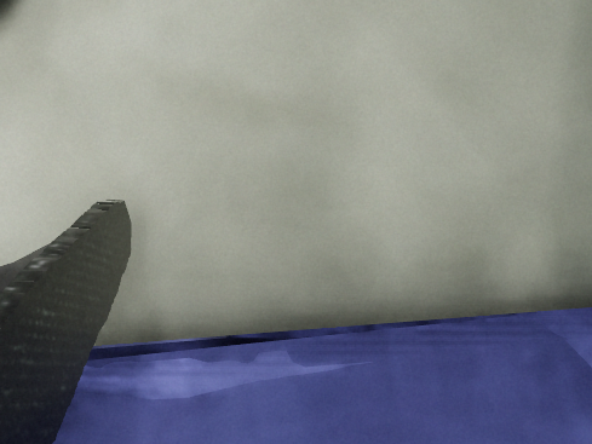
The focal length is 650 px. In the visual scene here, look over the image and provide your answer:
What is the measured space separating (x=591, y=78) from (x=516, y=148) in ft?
0.08

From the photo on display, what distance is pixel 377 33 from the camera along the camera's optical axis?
0.14 metres

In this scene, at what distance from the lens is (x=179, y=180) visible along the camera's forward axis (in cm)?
15.0

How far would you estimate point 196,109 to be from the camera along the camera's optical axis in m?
0.15

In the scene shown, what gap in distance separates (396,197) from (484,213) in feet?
0.07

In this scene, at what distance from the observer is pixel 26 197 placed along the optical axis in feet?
0.50

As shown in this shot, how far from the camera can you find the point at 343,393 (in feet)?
0.42

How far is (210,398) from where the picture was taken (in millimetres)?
130

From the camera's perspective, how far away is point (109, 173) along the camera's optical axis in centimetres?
15.1

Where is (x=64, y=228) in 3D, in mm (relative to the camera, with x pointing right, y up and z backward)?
(-51, -1, -153)

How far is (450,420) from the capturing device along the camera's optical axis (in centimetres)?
12.7

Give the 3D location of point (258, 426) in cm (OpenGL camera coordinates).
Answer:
(-0.7, -3.8, -12.9)

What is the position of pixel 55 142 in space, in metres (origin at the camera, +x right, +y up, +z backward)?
(-0.054, 0.019, -0.152)

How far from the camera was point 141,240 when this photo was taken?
0.496 ft
